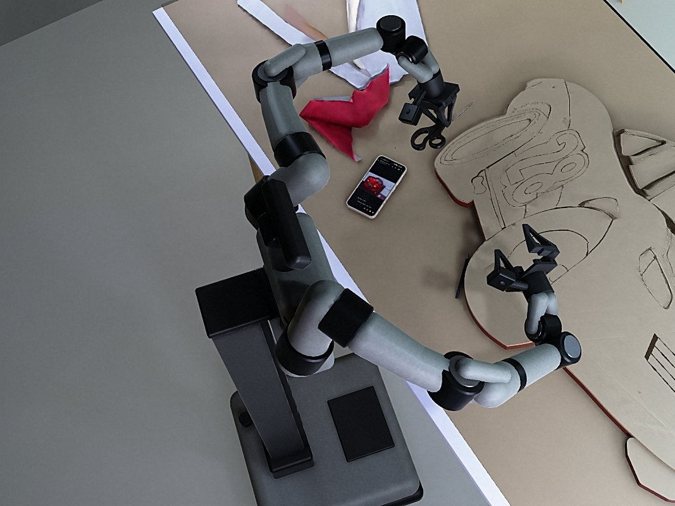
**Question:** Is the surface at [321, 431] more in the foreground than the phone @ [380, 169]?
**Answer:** no

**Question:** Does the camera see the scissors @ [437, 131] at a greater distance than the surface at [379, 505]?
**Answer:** no

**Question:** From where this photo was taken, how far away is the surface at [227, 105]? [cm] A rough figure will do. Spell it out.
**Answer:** two hundred twenty-four centimetres

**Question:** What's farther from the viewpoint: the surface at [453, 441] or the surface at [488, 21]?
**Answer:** the surface at [488, 21]

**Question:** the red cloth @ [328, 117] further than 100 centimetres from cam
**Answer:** yes

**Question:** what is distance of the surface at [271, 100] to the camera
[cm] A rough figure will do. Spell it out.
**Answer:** one hundred seventy-nine centimetres

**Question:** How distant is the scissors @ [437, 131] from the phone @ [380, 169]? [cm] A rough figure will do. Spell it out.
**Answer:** eighteen centimetres

